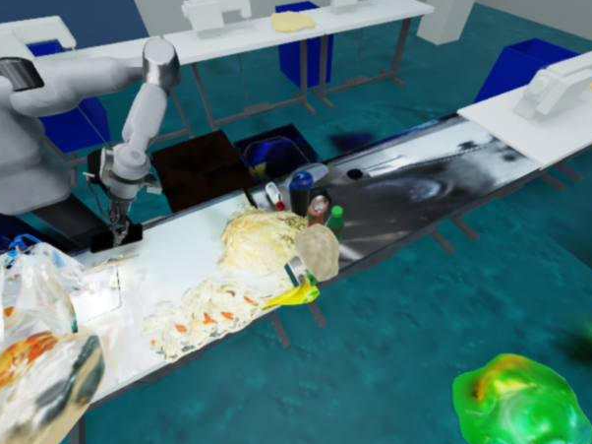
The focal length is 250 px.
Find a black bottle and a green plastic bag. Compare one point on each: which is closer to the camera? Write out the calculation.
Black bottle: pixel (298, 187), depth: about 81.1 cm
Green plastic bag: pixel (538, 427), depth: about 97.8 cm
Depths: 81.1 < 97.8
Closer to the camera: black bottle
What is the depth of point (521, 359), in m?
1.120
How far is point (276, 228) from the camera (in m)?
0.815
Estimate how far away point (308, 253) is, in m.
0.619
